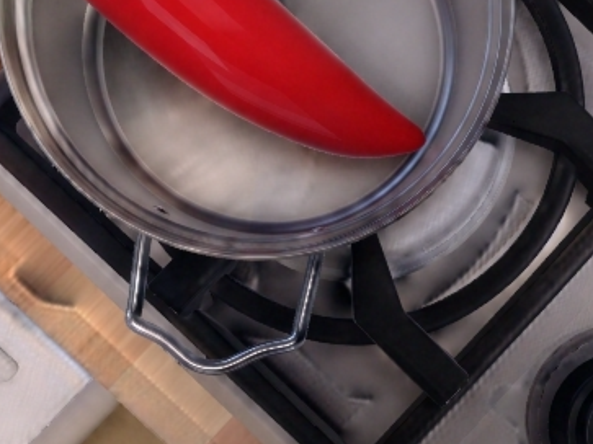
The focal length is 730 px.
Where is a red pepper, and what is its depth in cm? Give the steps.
Position in the image: (206, 49)
Edges: (212, 101), (287, 9)
Apparent span = √((287 - 212)² + (101 - 9)²) = 119 px
True span ≈ 2.3 cm
Depth = focal length × true span / apparent span = 730 × 2.3 / 119 = 14.1 cm
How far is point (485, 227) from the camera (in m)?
0.19
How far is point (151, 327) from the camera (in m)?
0.14
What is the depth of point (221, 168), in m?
0.17
